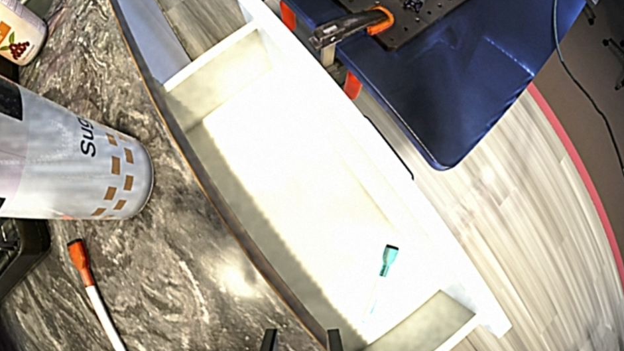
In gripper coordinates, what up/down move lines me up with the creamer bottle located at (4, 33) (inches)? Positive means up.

9.9

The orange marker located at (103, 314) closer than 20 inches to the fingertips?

Yes.

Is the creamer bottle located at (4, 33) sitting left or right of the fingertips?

left

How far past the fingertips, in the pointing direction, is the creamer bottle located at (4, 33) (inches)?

0.5

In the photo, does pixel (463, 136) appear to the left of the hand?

No.

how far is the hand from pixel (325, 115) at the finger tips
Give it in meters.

0.227

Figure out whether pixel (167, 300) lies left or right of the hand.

left

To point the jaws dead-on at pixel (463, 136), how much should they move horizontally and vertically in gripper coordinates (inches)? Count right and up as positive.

[7.4, 5.7]

